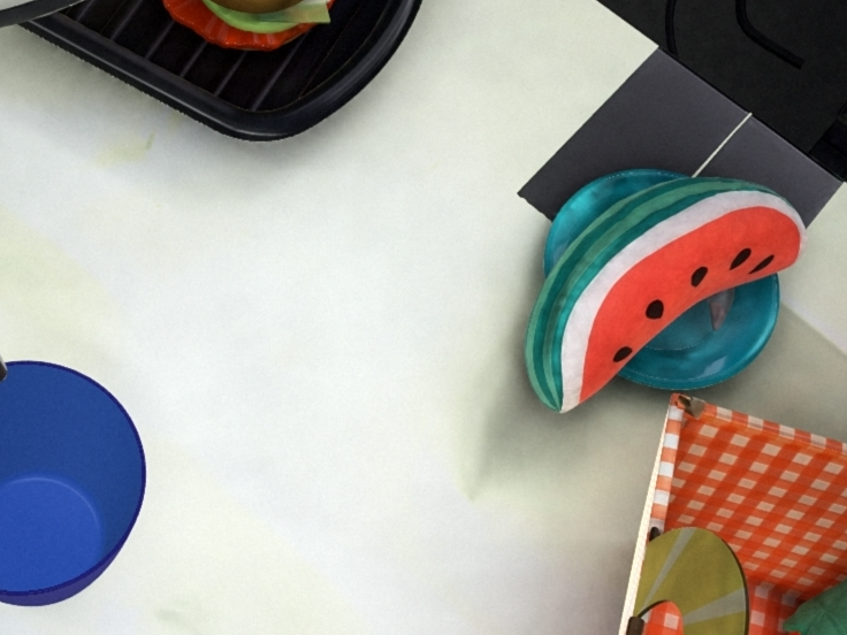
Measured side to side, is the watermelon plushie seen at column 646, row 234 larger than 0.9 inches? Yes.
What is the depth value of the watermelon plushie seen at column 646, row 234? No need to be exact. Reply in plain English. It's 21 inches away.
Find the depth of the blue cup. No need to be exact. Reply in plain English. 20 inches.
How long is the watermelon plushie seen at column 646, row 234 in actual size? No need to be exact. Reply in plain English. Looks like 5 inches.
